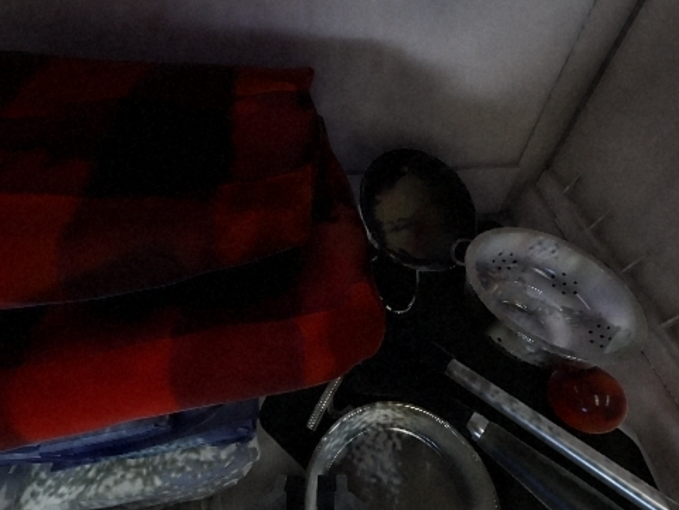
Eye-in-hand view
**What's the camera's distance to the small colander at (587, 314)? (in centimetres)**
24.4 cm

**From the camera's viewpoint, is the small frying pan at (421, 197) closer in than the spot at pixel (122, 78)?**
no

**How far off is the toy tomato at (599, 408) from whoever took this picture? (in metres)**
0.202 m

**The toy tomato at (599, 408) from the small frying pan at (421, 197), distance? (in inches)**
6.4 in

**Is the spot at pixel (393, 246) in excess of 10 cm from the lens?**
yes

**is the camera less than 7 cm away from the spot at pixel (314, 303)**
no

